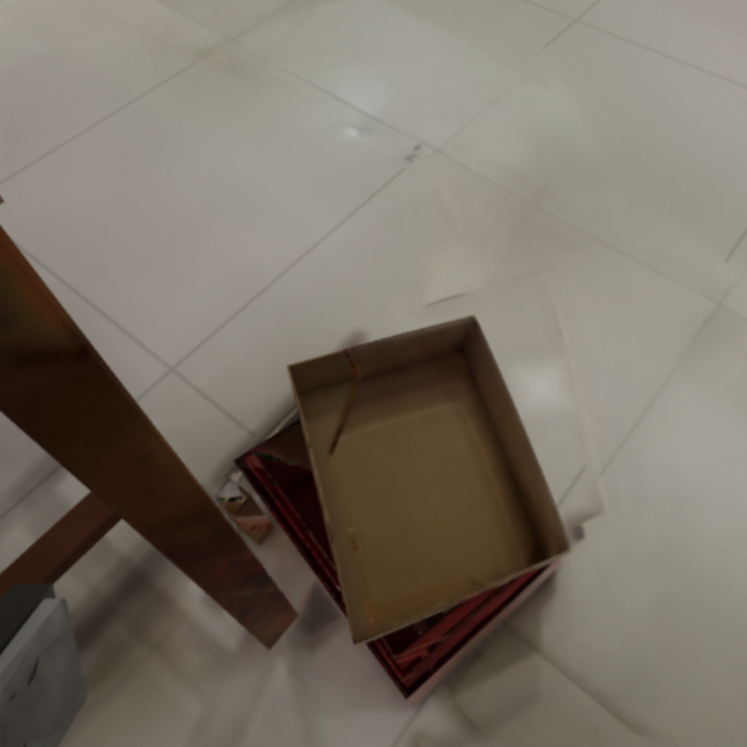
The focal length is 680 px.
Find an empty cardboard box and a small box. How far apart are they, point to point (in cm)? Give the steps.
Empty cardboard box: at (409, 534), depth ≈ 80.8 cm
Small box: at (254, 518), depth ≈ 87.1 cm
Gap across the image ≈ 20.3 cm
Depth gap = 87.1 - 80.8 = 6.3 cm
Straight-line distance = √(gap across the image² + depth gap²) = √(20.3² + 6.3²) = 21.3 cm
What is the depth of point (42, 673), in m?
0.07
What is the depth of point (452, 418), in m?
0.90
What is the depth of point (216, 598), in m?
0.65
